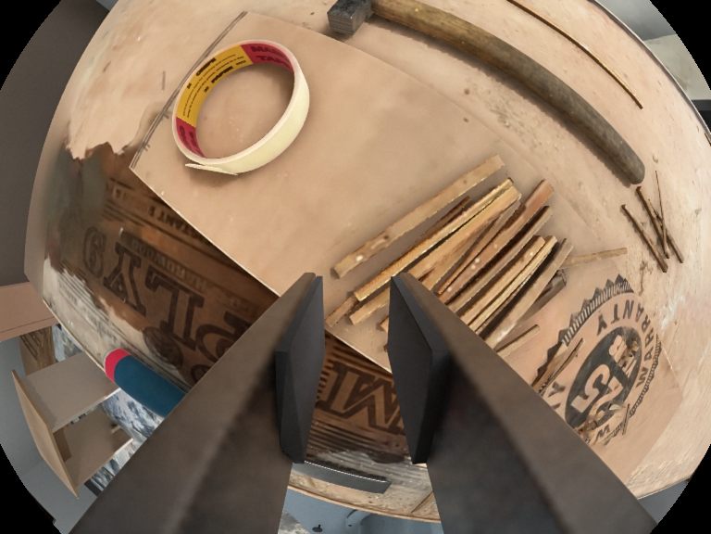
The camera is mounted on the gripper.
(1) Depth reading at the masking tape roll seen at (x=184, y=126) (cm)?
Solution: That's 13.6 cm.
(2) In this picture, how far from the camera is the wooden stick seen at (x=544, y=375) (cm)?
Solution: Somewhere near 14.7 cm.
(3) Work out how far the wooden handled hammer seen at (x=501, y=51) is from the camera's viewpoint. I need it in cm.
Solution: 13.1 cm, roughly.
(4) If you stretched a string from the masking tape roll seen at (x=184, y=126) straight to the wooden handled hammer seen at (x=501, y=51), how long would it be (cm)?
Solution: They're about 22.1 cm apart.
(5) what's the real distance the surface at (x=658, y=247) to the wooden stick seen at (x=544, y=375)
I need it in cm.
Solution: Around 19.8 cm.
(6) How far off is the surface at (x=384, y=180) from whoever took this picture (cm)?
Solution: 14.7 cm, roughly.
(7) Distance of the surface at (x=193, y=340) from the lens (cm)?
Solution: It's 18.3 cm away.
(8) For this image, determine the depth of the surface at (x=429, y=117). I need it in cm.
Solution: I'd say 14.1 cm.
